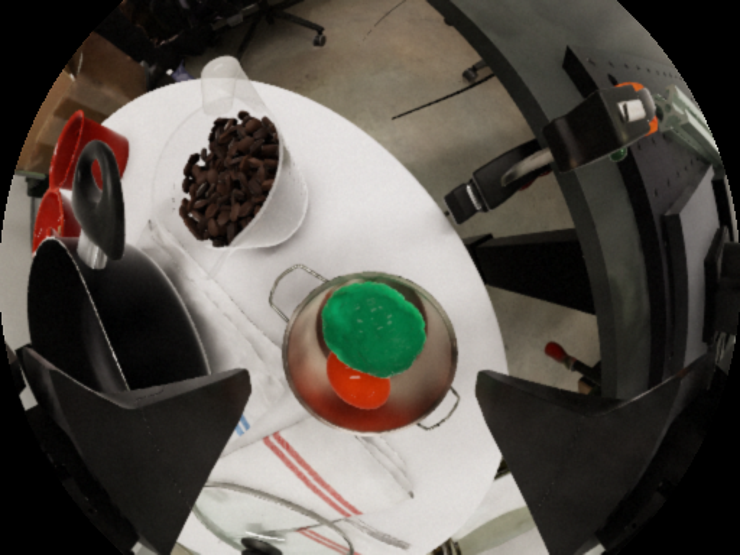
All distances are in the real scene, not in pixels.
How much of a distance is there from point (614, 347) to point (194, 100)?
1.269 feet

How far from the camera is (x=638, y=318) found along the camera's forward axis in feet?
0.275

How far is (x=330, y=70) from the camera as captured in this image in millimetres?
814

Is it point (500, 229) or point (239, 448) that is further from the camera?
point (500, 229)

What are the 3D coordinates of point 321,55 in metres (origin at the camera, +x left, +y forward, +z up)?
(0.211, 0.805, 0.967)

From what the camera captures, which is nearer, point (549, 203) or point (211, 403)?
point (211, 403)

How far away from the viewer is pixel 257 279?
0.188 metres

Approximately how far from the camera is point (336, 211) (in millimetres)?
184

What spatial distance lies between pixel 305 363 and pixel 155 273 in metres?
0.135

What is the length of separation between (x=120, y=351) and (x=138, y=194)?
0.632 ft

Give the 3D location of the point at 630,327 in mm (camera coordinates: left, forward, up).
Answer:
(-141, 84, -27)

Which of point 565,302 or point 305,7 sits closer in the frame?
point 565,302

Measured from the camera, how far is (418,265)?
18.8cm

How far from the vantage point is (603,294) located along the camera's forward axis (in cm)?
8.8

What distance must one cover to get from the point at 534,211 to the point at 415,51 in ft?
2.844

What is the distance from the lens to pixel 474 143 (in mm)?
844

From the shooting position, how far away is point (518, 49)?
0.242 ft
